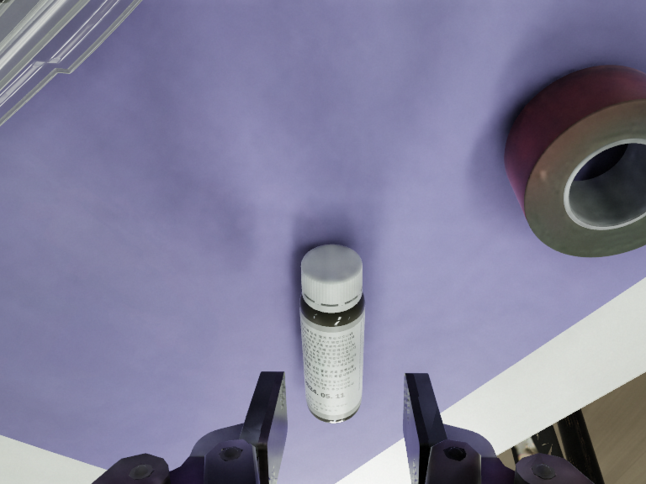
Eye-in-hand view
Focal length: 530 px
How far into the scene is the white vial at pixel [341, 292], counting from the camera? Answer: ~17.6 cm.
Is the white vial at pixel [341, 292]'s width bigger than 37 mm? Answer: No.
